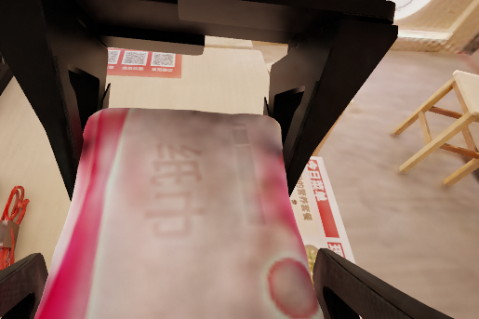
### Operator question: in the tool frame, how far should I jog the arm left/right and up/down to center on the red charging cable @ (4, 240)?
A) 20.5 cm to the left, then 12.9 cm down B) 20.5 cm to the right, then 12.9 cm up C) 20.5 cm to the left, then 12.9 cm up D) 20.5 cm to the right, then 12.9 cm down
A)

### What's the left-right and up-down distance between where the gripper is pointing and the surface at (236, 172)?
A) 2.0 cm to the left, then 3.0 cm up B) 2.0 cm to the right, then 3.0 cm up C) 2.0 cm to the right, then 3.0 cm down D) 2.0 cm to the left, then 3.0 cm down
B)

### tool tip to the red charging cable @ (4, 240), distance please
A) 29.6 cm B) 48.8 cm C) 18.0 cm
A)

